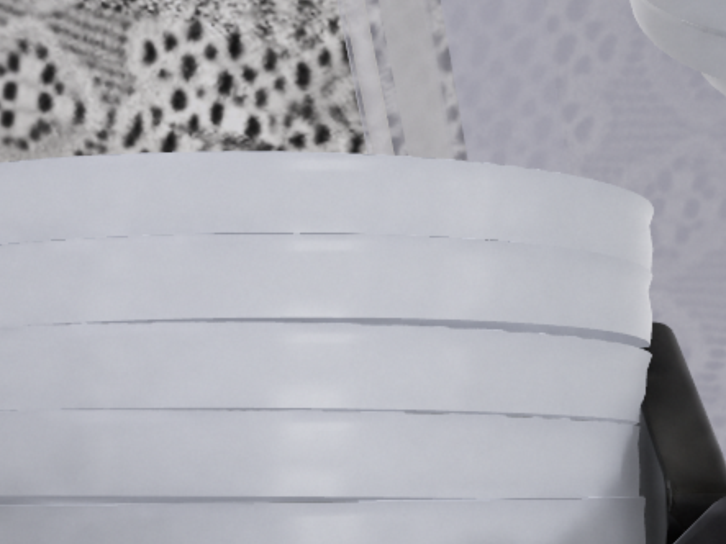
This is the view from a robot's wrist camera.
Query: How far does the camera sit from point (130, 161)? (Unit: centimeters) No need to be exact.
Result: 16
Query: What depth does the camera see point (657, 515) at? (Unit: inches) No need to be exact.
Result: 7
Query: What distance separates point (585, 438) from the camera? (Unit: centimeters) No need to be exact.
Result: 17
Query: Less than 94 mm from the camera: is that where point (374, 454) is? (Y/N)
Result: N
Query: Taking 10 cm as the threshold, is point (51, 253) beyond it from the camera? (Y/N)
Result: Y
